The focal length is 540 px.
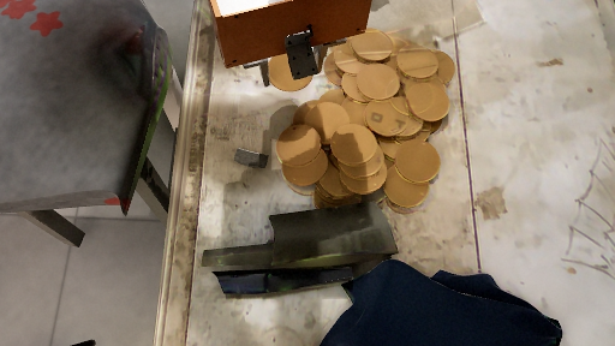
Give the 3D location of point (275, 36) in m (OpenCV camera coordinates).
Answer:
(-0.032, -0.136, 0.543)

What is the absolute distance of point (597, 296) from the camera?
0.619m

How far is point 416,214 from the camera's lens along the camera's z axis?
0.651 metres

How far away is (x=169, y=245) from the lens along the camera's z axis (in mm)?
631

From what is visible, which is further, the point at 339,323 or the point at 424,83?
the point at 424,83

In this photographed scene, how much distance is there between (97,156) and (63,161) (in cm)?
5.1

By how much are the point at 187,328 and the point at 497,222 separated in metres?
0.379

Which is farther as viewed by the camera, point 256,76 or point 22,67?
point 22,67

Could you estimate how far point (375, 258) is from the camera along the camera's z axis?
0.623m

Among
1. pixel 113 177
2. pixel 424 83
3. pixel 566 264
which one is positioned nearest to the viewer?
pixel 566 264

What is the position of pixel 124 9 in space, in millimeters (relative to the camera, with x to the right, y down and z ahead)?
(-303, -271, 899)

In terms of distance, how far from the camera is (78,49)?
0.856m

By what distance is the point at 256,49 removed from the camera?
21.77 inches

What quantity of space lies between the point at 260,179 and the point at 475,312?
0.288 metres

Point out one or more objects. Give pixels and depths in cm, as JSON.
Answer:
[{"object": "tan disc", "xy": [389, 124], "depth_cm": 68.1}, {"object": "long dark strip", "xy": [245, 278], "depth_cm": 60.7}, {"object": "curved grey sheet", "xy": [303, 232], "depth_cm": 62.1}]

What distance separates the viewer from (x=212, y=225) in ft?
2.104

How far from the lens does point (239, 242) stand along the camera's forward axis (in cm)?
63.4

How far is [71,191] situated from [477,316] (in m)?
0.593
